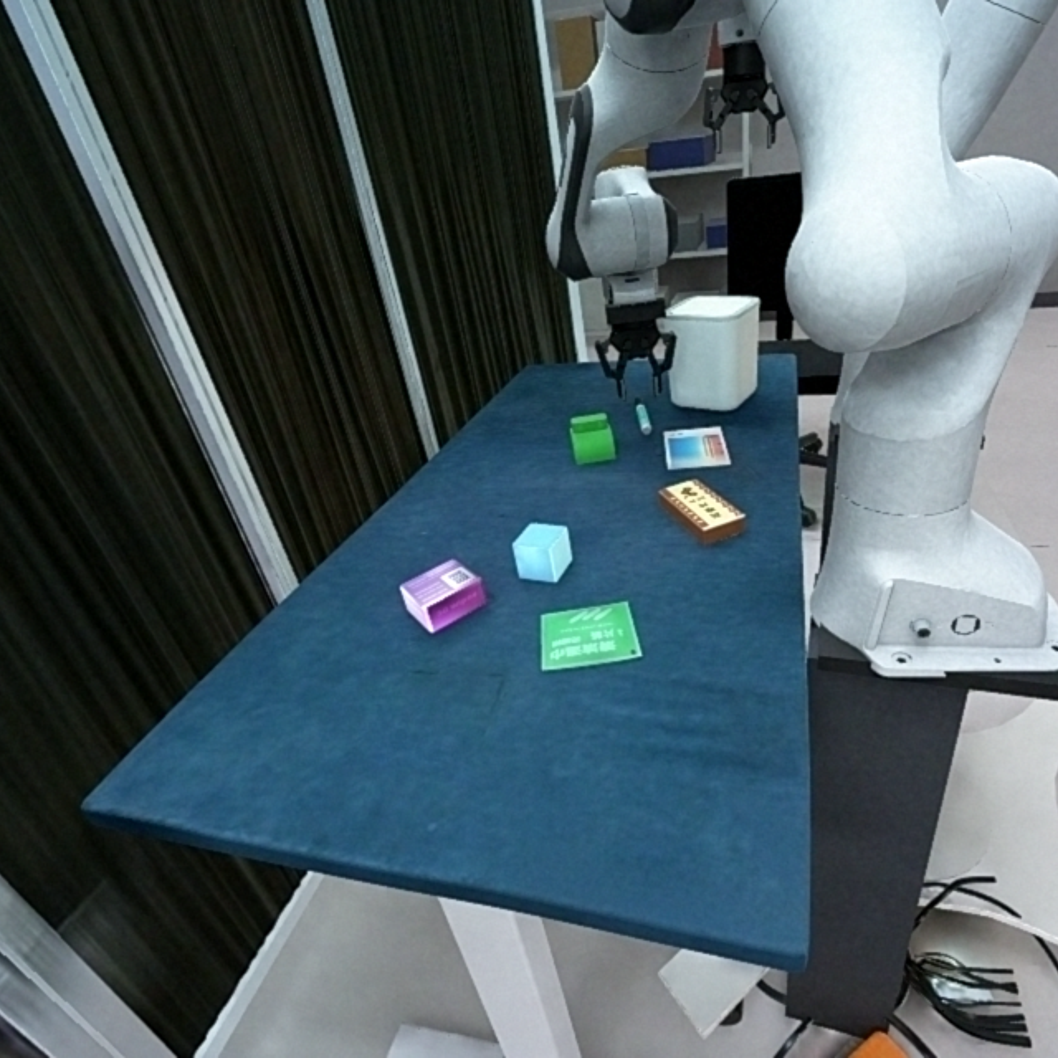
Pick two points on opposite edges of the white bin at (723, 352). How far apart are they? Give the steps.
Physical size ~ 20.5 cm
Opposite edges: (711, 296), (711, 409)
Size in pixels = 409 - 296 = 113 px
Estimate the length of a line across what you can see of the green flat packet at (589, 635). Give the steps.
Physical size ~ 9.5 cm
Opposite edges: (542, 643), (634, 629)
Size in pixels = sqrt((634 - 542)**2 + (643 - 629)**2) = 93 px
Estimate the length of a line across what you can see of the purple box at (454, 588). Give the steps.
Physical size ~ 8.8 cm
Opposite edges: (410, 611), (480, 576)
Size in pixels = sqrt((480 - 410)**2 + (611 - 576)**2) = 78 px
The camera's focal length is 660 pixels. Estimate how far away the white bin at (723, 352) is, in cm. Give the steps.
Distance from the camera = focal length * physical size / size in pixels = 660 * 20.5 / 113 = 119.7 cm
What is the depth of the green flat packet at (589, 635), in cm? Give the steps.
Distance from the camera = focal length * physical size / size in pixels = 660 * 9.5 / 93 = 67.4 cm
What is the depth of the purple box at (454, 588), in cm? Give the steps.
Distance from the camera = focal length * physical size / size in pixels = 660 * 8.8 / 78 = 74.5 cm
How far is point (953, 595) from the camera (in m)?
0.559
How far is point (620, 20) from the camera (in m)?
0.550
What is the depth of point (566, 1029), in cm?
83.8
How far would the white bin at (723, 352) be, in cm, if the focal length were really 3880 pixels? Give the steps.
Distance from the camera = focal length * physical size / size in pixels = 3880 * 20.5 / 113 = 703.9 cm
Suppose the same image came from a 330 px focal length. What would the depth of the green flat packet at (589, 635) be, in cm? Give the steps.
Distance from the camera = focal length * physical size / size in pixels = 330 * 9.5 / 93 = 33.7 cm
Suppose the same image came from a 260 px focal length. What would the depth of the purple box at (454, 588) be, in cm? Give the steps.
Distance from the camera = focal length * physical size / size in pixels = 260 * 8.8 / 78 = 29.3 cm
